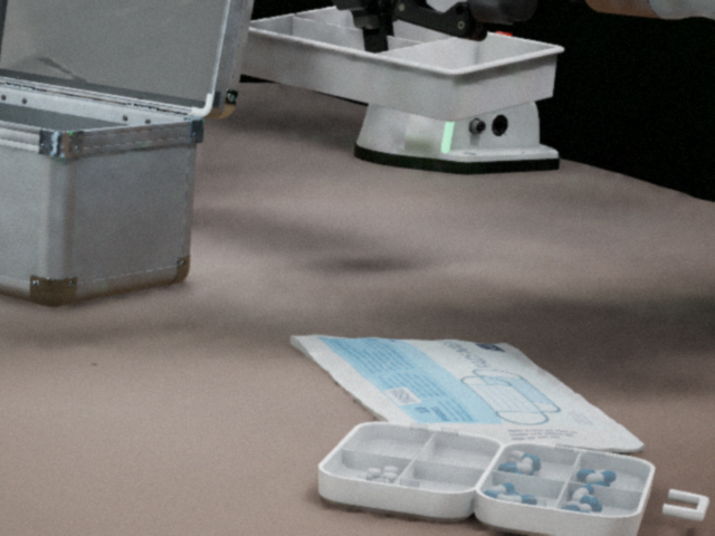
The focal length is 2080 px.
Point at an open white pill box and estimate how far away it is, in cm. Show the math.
Pixel: (465, 469)
Edge pixels: (325, 458), (646, 503)
Size in the image = √((646 - 325)² + (503 - 458)²) = 324 px
Real size ≈ 16.3 cm
Distance from the camera = focal length · real size / size in the image = 2080 · 16.3 / 324 = 104.6 cm
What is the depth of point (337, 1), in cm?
163.7
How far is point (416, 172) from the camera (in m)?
2.174
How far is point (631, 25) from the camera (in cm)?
226.0
